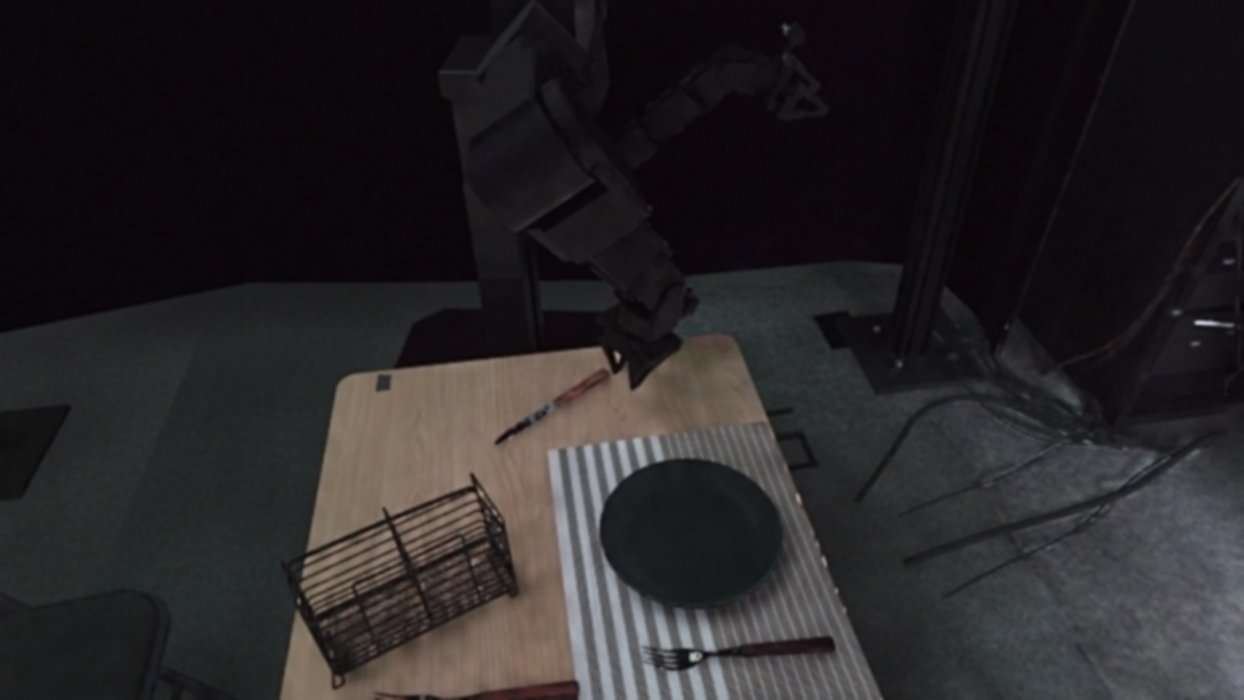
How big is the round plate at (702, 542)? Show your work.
True size: about 21.1 cm
Opposite edges: (599, 533), (782, 533)
Apparent size = 782 - 599 = 183 px
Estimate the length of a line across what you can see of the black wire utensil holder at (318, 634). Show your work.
True size: about 20.8 cm
Opposite edges: (306, 626), (505, 523)
Apparent size = sqrt((505 - 306)^2 + (626 - 523)^2) = 224 px
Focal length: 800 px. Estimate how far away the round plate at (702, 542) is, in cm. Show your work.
Distance from the camera = focal length * true size / apparent size = 800 * 21.1 / 183 = 92.2 cm
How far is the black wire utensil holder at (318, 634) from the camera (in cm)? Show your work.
Distance from the camera = focal length * true size / apparent size = 800 * 20.8 / 224 = 74.3 cm
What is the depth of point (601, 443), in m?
1.077
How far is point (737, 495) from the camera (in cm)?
98.5
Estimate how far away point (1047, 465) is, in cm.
181.8
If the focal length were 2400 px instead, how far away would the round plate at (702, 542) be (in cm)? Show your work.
Distance from the camera = focal length * true size / apparent size = 2400 * 21.1 / 183 = 276.7 cm
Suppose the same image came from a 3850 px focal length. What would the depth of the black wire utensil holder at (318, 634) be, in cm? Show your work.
Distance from the camera = focal length * true size / apparent size = 3850 * 20.8 / 224 = 357.5 cm
